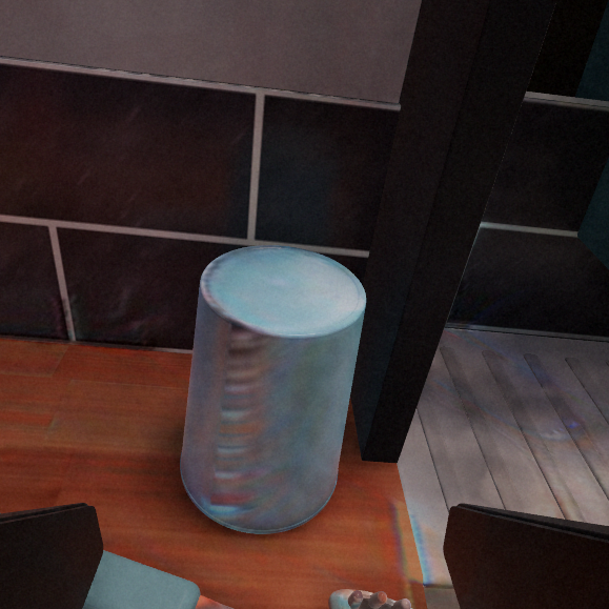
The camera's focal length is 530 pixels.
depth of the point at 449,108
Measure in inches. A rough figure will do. 4 inches
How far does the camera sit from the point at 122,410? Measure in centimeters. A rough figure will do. 17 centimeters
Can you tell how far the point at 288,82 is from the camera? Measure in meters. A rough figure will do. 0.14 meters
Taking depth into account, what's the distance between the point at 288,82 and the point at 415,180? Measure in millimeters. 46 millimeters
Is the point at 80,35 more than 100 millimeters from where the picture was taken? yes
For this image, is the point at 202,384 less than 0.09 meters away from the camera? no
